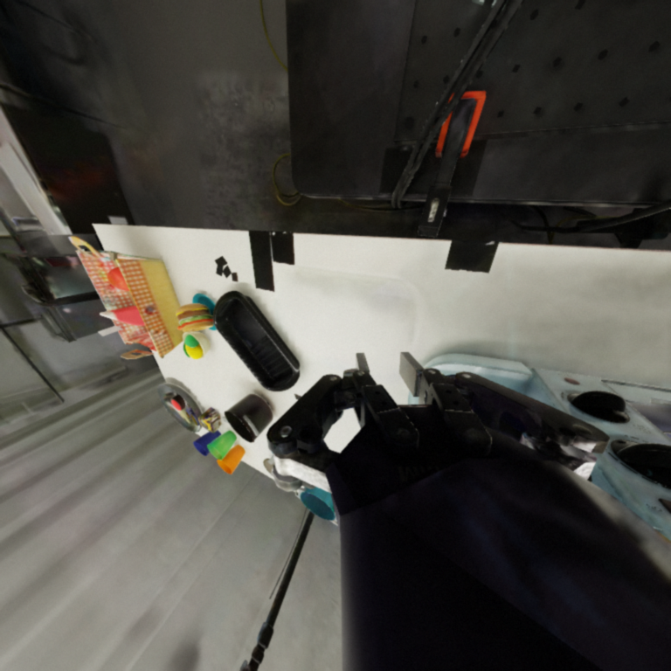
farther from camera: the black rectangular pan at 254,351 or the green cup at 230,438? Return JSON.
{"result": "green cup"}
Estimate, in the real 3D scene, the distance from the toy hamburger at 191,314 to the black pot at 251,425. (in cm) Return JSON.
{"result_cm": 30.1}
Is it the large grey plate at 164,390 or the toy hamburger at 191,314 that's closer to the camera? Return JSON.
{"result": "toy hamburger"}
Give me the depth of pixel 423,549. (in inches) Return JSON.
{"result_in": 1.4}
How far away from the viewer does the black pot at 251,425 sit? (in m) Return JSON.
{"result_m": 0.482}
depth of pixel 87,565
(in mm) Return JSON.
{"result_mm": 766}
